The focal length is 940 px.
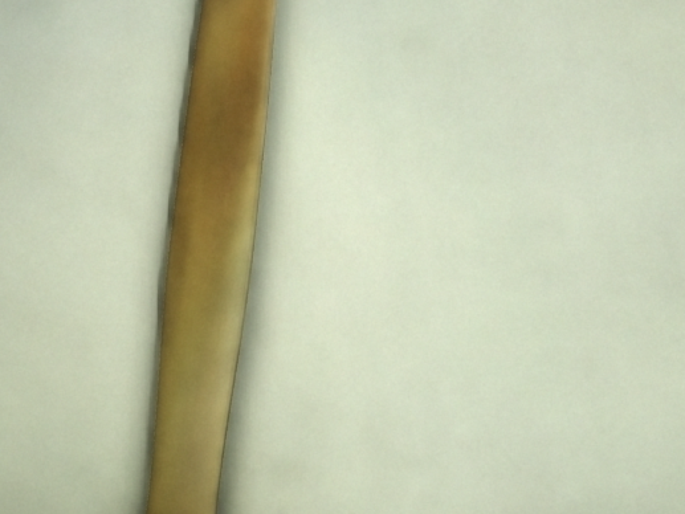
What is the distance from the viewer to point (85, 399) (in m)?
0.271

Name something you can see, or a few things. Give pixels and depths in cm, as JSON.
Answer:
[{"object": "wooden spoon", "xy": [183, 425], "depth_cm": 25.6}]

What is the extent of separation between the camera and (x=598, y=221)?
0.868ft

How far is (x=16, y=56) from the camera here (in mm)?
297

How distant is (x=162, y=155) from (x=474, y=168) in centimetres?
9.4

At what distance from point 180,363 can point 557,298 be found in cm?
10.6

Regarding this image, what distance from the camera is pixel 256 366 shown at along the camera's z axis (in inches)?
10.51

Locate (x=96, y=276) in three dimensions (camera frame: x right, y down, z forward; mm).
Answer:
(-74, 6, 278)

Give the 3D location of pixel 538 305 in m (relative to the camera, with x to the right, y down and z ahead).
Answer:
(0.054, 0.013, 0.261)

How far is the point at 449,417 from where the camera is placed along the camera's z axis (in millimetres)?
258

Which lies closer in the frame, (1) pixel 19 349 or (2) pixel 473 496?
(2) pixel 473 496

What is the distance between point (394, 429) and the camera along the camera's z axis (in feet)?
0.849

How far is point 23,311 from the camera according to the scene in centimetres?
27.9

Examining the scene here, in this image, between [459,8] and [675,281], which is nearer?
[675,281]

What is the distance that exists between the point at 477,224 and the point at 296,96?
0.220 feet

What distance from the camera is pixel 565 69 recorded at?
27.5 centimetres

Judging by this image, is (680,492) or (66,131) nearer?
(680,492)

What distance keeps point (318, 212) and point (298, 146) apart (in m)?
0.022
